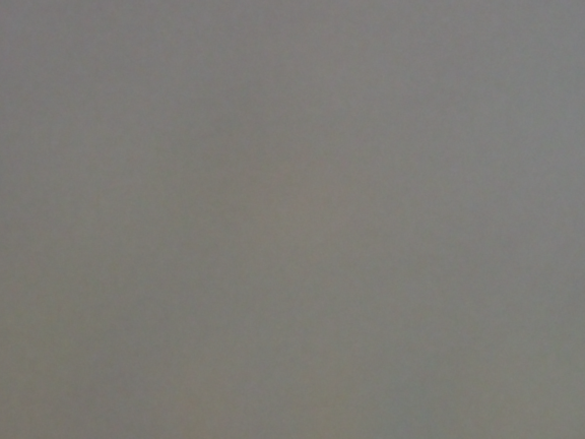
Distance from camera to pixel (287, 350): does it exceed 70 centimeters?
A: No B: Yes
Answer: B
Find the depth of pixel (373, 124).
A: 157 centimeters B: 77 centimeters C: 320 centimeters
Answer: A
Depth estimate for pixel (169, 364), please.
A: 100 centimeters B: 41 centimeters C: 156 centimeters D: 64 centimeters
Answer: C
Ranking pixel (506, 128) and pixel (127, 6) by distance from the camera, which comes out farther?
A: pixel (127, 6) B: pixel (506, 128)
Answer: B
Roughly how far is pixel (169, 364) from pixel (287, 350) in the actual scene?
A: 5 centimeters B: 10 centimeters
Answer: B
